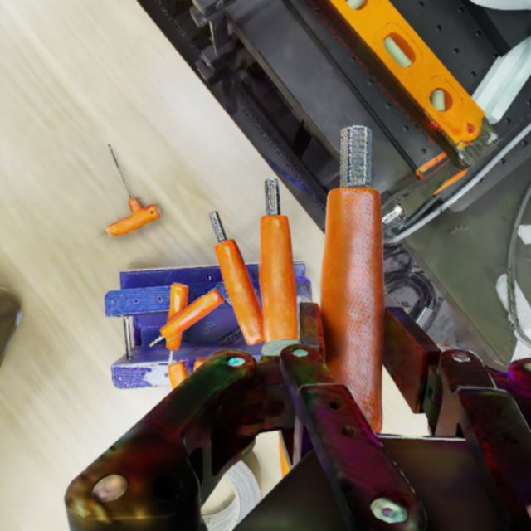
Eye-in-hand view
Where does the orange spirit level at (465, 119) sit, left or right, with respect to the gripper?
right
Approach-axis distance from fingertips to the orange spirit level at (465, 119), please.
roughly 22.5 cm
